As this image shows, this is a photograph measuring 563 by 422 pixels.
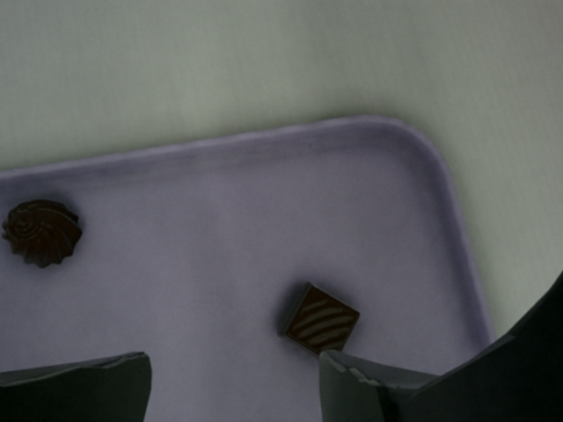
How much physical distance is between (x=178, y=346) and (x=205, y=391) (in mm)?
22

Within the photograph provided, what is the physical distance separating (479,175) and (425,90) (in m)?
0.049

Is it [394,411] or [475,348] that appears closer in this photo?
[394,411]

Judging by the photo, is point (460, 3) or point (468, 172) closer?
point (468, 172)

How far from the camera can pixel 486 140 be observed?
0.228 metres

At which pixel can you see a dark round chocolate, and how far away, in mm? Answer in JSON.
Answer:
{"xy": [33, 220], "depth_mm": 184}

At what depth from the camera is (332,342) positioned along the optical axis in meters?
0.185

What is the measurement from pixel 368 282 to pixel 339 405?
0.437 feet

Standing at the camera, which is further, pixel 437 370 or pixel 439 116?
pixel 439 116

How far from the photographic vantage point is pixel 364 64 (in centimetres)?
23.4

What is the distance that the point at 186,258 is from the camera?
0.205 m

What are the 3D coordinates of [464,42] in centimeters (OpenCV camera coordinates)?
(9.3, -8.5, 23.9)

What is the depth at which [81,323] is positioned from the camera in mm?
196

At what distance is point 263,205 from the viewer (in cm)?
21.2

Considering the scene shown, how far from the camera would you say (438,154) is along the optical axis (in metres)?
0.208

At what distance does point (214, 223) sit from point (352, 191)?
6.5 cm

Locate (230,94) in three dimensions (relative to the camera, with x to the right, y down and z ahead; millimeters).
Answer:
(-25, -57, 227)

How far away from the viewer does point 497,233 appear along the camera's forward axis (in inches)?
8.58
